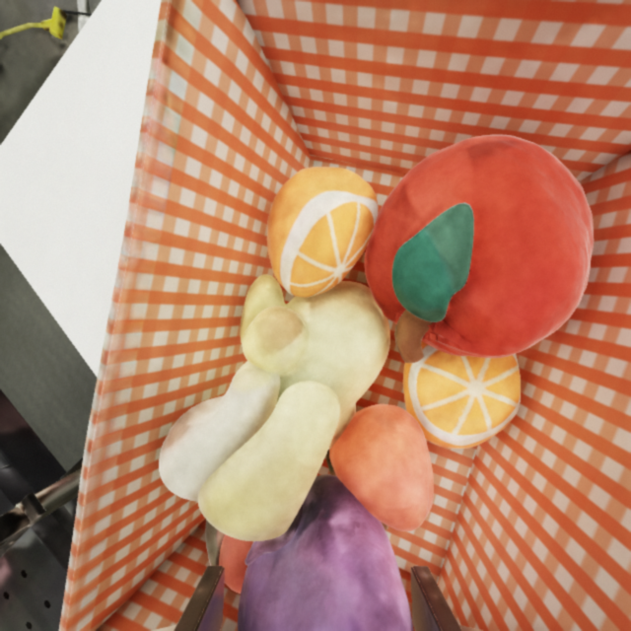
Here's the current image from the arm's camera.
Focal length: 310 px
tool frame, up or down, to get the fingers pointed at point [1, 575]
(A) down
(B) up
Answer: (A)
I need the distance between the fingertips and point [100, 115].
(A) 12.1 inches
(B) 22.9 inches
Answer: (A)
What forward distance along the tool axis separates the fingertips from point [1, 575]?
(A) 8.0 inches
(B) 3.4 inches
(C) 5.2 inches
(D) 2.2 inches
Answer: (B)
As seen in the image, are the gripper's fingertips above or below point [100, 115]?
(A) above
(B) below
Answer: (B)
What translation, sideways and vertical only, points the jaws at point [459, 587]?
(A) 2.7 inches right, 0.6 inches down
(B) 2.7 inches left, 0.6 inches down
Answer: (A)
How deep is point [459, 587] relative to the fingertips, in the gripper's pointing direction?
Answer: 0.8 inches
